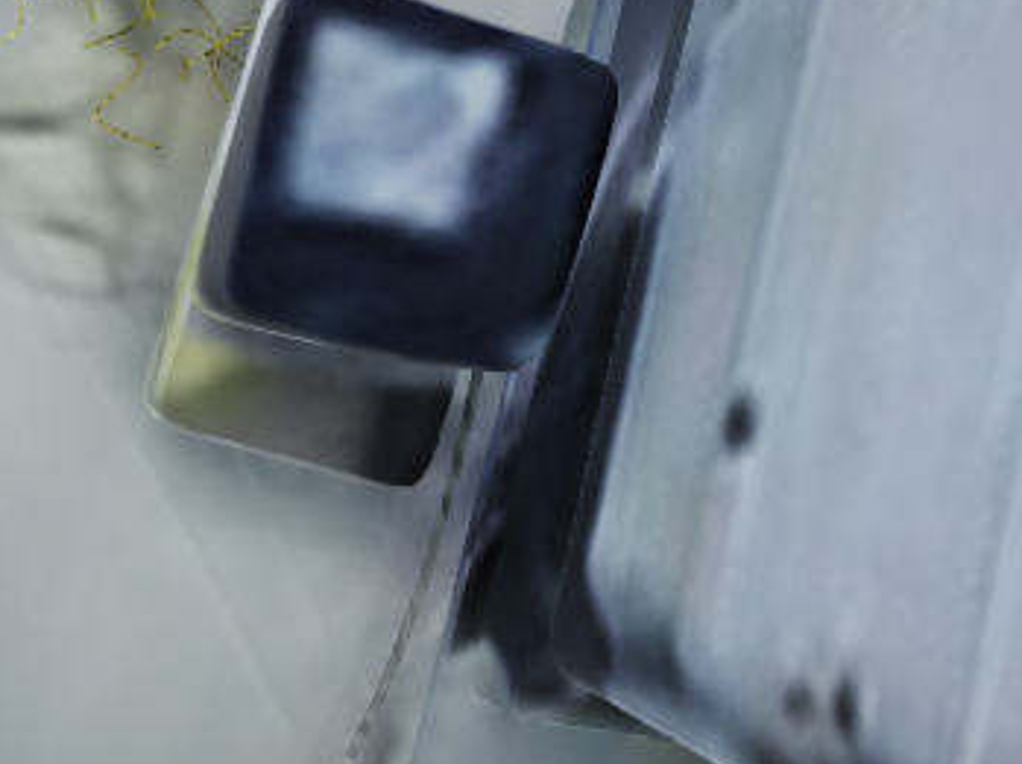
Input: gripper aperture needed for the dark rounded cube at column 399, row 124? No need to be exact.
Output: 6 cm
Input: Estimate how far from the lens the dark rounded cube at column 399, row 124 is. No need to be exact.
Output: 22 cm
